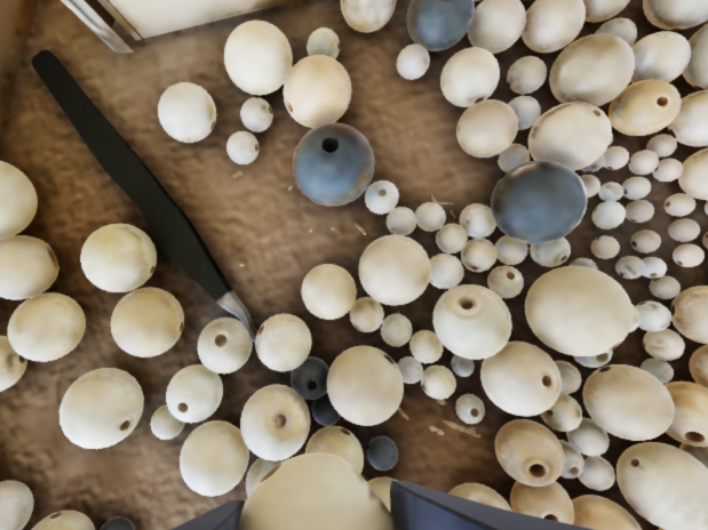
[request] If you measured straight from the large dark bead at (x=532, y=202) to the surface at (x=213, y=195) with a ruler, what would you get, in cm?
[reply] 11.1
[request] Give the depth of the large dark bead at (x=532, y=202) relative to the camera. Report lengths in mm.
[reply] 134
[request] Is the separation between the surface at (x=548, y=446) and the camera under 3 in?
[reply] No.
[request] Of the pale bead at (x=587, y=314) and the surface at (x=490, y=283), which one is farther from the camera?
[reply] surface at (x=490, y=283)
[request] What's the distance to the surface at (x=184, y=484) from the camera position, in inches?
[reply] 6.0
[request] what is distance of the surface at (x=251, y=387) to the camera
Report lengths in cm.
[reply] 15.3
